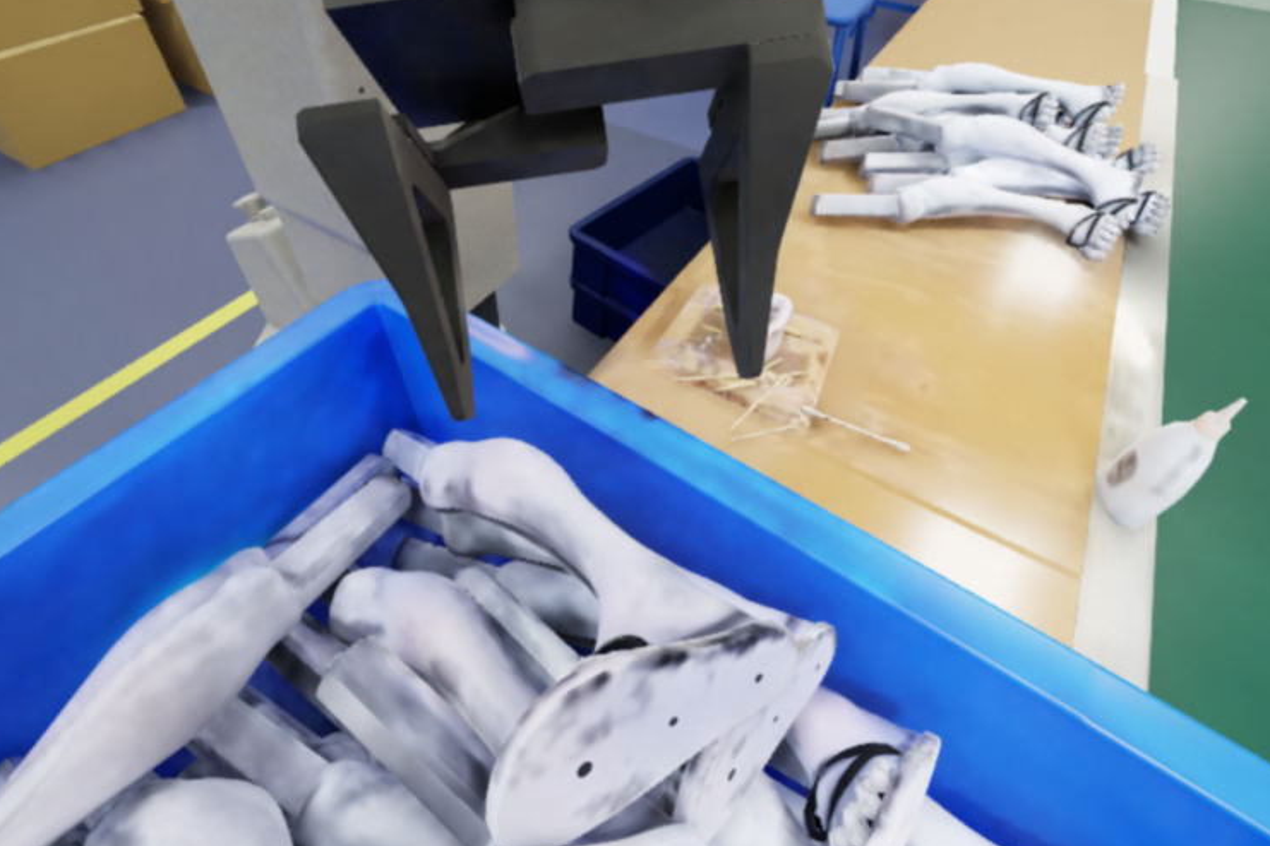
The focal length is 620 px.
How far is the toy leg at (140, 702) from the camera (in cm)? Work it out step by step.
Real span: about 3.7 cm
Edges: (115, 671), (179, 748)
Span in pixels = sqrt((179 - 115)^2 + (748 - 671)^2) = 100 px
Depth = focal length * real span / span in pixels = 620 * 3.7 / 100 = 22.9 cm
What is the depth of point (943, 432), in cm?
46.7
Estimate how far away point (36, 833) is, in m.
0.200
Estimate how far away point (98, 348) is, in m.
1.518
